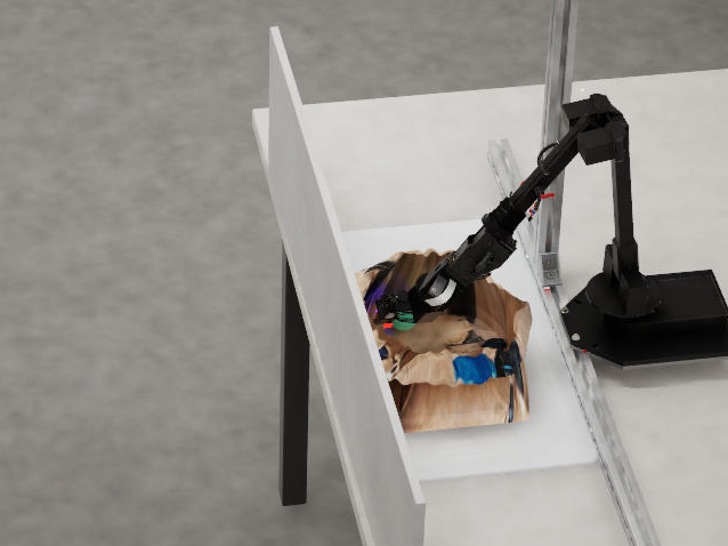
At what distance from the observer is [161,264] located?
5801 mm

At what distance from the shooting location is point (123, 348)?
5618 millimetres

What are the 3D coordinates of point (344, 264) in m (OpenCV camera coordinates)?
(-0.026, -0.011, 4.217)

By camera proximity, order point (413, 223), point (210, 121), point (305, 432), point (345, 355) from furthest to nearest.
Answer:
1. point (210, 121)
2. point (305, 432)
3. point (413, 223)
4. point (345, 355)

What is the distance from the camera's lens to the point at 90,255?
5.816m

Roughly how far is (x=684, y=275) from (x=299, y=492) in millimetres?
987

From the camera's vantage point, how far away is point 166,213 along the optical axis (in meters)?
5.916

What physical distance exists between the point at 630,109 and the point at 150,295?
1.139 metres

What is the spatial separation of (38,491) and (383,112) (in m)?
0.912

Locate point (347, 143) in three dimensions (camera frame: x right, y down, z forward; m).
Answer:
(-0.024, -0.191, 4.861)

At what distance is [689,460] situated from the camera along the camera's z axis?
14.218ft

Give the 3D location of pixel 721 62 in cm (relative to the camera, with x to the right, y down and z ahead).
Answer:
(68.8, -40.5, 633.2)

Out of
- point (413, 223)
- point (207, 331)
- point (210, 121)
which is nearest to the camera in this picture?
point (413, 223)

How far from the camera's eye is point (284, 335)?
509.7 centimetres

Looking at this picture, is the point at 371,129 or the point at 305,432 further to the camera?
the point at 305,432

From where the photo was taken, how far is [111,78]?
6.237 metres

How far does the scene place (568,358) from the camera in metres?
4.443

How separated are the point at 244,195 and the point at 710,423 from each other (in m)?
1.743

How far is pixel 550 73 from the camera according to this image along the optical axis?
4.380m

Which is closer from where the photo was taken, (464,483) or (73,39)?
(464,483)

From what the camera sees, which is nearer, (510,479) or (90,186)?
(510,479)

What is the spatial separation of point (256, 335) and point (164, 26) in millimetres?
948

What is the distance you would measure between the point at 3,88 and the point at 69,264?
550 mm
